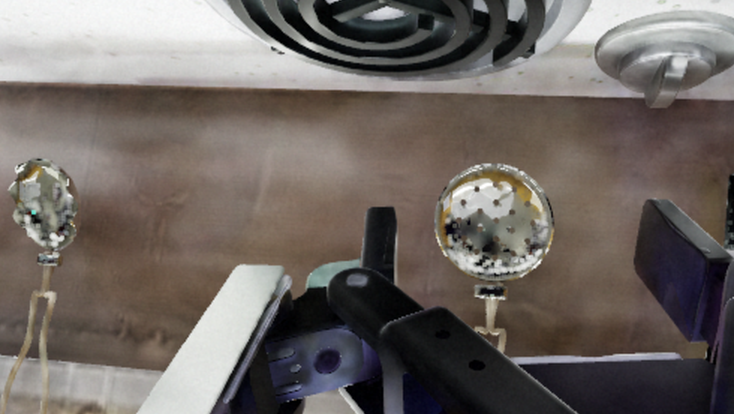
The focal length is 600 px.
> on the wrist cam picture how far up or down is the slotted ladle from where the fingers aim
Down: 1.4 inches
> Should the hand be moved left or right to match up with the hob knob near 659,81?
Right
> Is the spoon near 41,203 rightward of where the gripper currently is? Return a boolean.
False
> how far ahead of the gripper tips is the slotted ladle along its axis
2.0 inches
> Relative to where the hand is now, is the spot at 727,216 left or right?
Right
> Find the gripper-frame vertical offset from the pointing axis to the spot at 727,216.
Down: 0.6 inches
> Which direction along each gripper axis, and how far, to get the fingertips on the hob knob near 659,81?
Right: 2.6 inches, up: 0.9 inches and forward: 2.8 inches
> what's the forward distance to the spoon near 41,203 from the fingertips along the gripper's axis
3.8 inches
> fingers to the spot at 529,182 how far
1.9 inches
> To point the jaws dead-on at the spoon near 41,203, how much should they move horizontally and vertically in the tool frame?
Left: 7.5 inches and down: 1.3 inches
